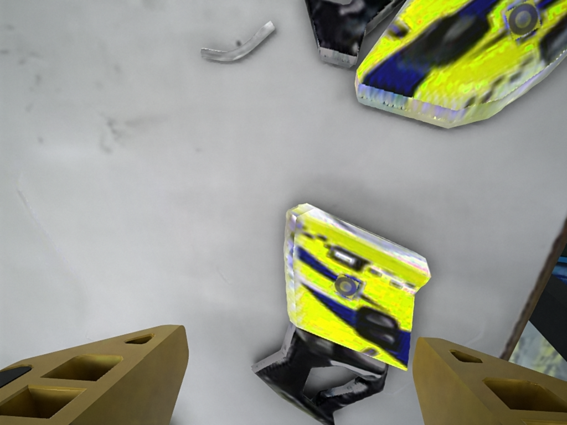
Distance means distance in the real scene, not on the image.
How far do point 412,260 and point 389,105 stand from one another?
0.161ft

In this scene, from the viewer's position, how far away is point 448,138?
0.342 feet

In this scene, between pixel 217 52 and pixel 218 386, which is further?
pixel 218 386

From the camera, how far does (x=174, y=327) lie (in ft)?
0.29

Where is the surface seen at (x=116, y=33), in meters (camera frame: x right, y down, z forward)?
(-0.057, -0.061, 0.112)

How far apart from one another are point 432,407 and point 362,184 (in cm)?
6.7

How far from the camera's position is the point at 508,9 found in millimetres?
80

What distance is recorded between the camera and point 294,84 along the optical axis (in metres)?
0.11

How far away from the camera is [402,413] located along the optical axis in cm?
13.7

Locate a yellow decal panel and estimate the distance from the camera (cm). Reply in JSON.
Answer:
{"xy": [344, 283], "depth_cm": 10.8}

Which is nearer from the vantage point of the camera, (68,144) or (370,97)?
(370,97)

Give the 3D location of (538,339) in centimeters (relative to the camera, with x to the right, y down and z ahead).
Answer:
(52.3, 26.1, 67.0)

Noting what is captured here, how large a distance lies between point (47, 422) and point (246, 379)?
0.347 feet

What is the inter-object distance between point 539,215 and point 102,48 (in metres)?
0.16

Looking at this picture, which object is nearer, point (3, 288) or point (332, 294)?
point (332, 294)

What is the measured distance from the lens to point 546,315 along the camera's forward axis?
0.35 meters

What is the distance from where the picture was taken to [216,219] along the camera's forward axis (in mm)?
126

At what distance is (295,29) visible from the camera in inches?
4.04
